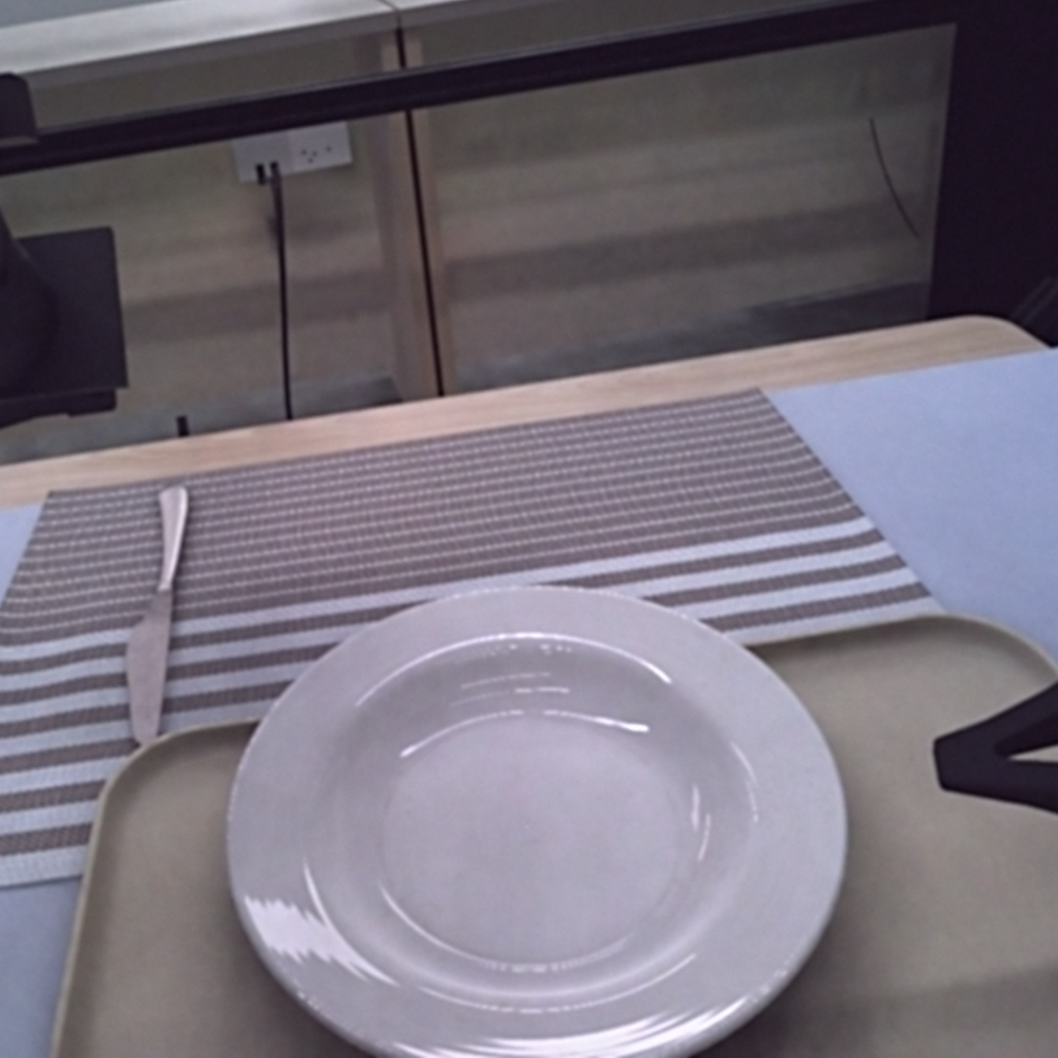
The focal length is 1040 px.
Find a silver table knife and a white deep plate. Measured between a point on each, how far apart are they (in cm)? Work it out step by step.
Silver table knife: at (146, 641), depth ≈ 50.5 cm
White deep plate: at (390, 824), depth ≈ 38.4 cm
Offset in the image plane ≈ 13.1 cm
Depth offset = 50.5 - 38.4 = 12.1 cm
Straight-line distance = √(offset in the image plane² + depth offset²) = √(13.1² + 12.1²) = 17.8 cm
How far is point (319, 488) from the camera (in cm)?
61.4
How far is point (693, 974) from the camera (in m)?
0.299
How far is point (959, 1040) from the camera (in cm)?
30.5
